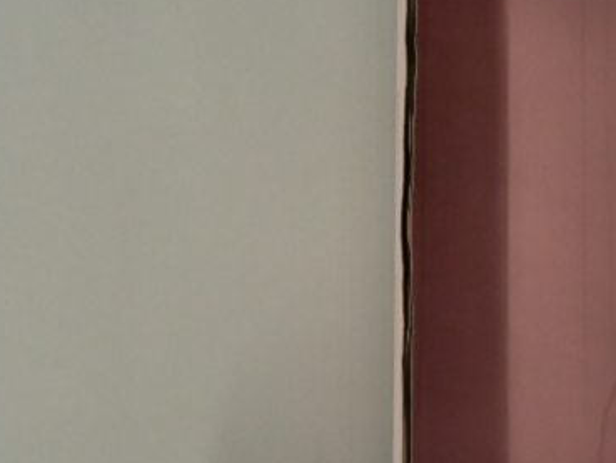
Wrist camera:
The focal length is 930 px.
[request] How far away does the spot at pixel (87, 228) sit from the point where this was shot? A rough figure will do.
[reply] 12 cm.
[request] How far away does the spot at pixel (272, 298) sit from the point where this was shot? A rough figure will do.
[reply] 12 cm.
[request] How far away does the spot at pixel (515, 97) sit from the point where this was shot? A rough figure will do.
[reply] 13 cm.
[request] How far away does the spot at pixel (433, 385) sit from the point where this was shot? A rough figure will do.
[reply] 12 cm.
[request] How far away does the spot at pixel (202, 263) sit from the point where this was shot? A rough figure will do.
[reply] 12 cm.
[request] How far away does the spot at pixel (25, 380) sit from the point where this was shot? A rough figure will do.
[reply] 12 cm.
[request] Where along the depth axis is the spot at pixel (136, 213), counting from the camera? A rough figure will do.
[reply] 12 cm.
[request] how far the spot at pixel (433, 385) from the spot at pixel (136, 213)
A rough figure will do.
[reply] 5 cm.
